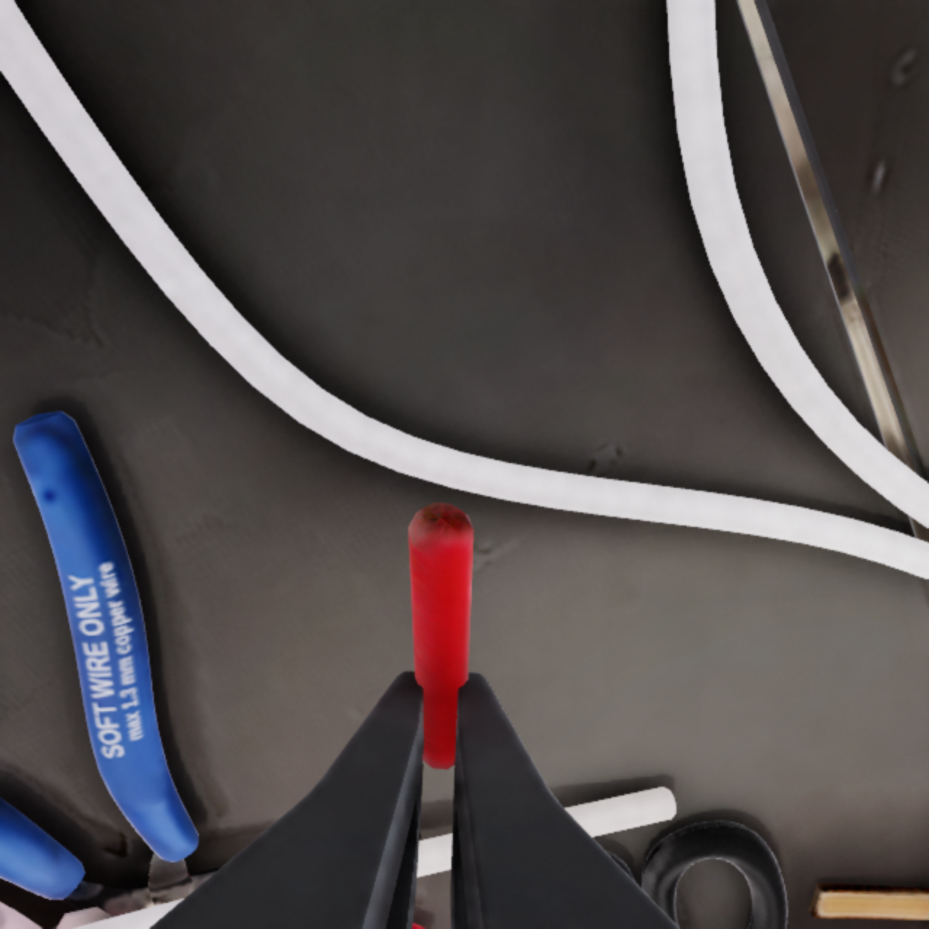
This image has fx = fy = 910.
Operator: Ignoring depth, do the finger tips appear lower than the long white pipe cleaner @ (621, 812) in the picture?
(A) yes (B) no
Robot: B
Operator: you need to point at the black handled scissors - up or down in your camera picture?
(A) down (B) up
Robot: A
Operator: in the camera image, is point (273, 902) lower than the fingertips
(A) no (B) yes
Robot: B
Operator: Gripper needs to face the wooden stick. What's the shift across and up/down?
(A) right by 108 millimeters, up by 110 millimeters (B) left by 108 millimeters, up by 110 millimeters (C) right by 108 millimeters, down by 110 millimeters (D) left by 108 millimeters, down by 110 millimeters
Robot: C
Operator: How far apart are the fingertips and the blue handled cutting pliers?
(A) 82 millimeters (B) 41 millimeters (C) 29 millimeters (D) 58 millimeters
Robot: A
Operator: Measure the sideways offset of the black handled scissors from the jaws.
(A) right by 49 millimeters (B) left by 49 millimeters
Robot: A
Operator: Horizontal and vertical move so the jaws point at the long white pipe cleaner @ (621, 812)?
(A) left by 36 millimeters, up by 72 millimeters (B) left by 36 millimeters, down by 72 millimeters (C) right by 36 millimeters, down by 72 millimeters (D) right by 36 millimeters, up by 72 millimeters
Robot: C
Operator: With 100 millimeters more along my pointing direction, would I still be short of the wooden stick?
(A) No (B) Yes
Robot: A
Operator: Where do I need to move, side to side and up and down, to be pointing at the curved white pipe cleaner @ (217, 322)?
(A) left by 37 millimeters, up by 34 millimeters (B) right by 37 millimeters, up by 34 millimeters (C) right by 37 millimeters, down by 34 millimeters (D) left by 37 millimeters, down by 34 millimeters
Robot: A
